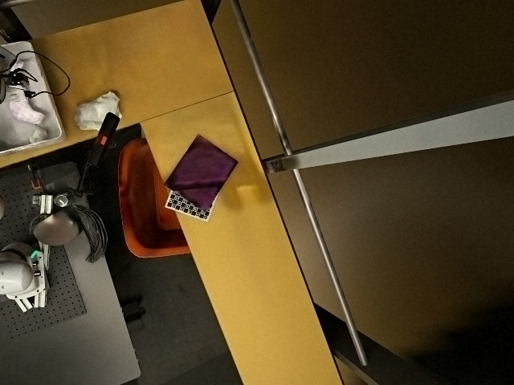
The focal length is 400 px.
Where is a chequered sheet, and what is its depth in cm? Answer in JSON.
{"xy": [176, 203], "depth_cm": 184.7}
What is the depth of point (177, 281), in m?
2.589
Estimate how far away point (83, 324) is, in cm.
173.5
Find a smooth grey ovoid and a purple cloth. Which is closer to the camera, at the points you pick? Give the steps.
Smooth grey ovoid: pixel (54, 226), depth ≈ 160.8 cm
Purple cloth: pixel (193, 168), depth ≈ 186.4 cm
Compare the depths: 160.8 < 186.4
Closer: smooth grey ovoid
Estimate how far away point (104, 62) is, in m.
1.764
